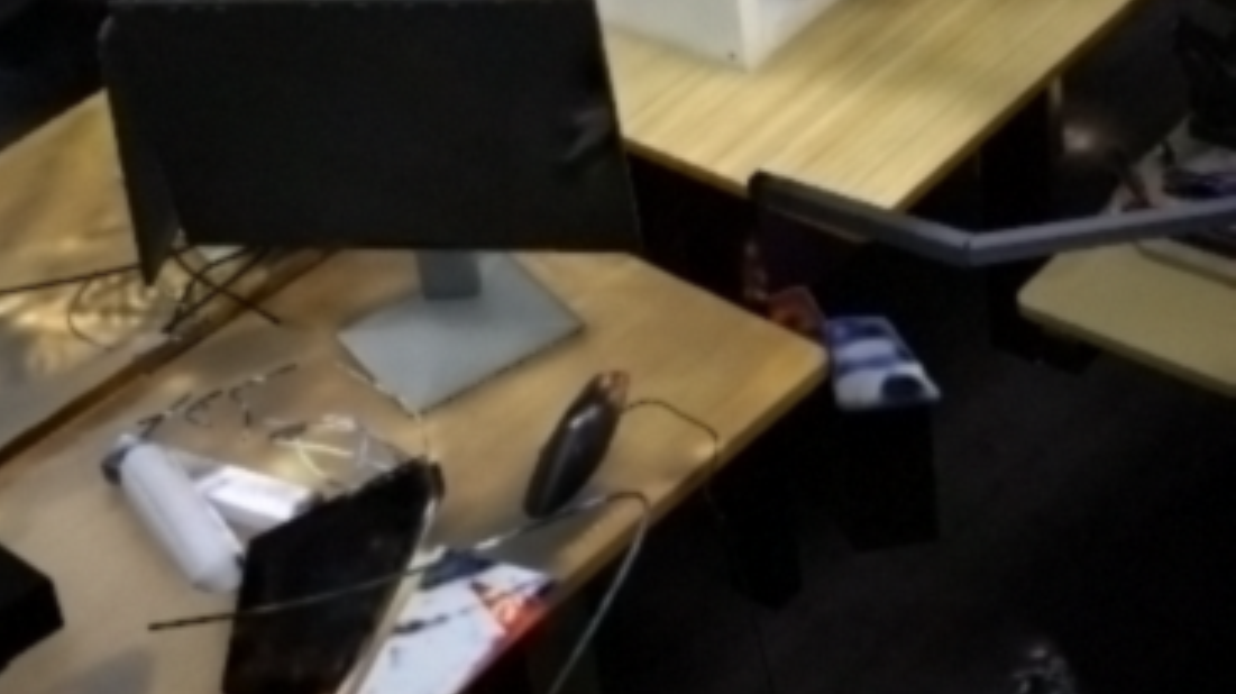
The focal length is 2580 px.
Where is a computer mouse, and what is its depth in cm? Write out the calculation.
Position in the image: (574, 453)
Opposite edges: (529, 518), (626, 372)
Apparent size = √((626 − 529)² + (518 − 372)²) = 175 px
Physical size ≈ 19.2 cm
Distance from the camera = focal length × physical size / apparent size = 2580 × 19.2 / 175 = 283.1 cm
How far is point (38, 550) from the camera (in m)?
2.76
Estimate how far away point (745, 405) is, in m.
2.75
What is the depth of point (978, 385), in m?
3.77
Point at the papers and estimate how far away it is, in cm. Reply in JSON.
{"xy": [415, 688], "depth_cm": 247.6}
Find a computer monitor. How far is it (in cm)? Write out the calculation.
Position in the image: (399, 166)
Opposite edges: (175, 209), (632, 200)
Apparent size = √((632 − 175)² + (209 − 200)²) = 457 px
Physical size ≈ 52.1 cm
Distance from the camera = focal length × physical size / apparent size = 2580 × 52.1 / 457 = 294.1 cm
